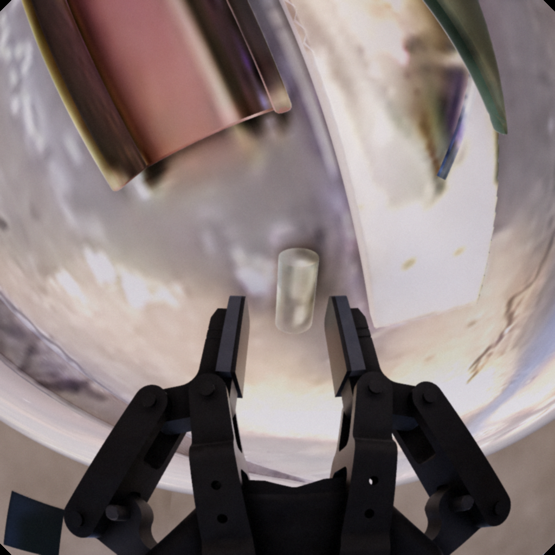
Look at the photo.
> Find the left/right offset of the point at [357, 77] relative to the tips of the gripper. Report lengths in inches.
That's 0.7 inches right.
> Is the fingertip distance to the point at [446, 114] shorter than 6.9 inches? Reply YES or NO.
YES
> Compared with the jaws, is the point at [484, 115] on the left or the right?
Pretty sure it's right.
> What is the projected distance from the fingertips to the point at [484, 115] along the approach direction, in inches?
Approx. 0.2 inches.
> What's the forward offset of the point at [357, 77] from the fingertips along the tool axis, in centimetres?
It's 0.5 centimetres.
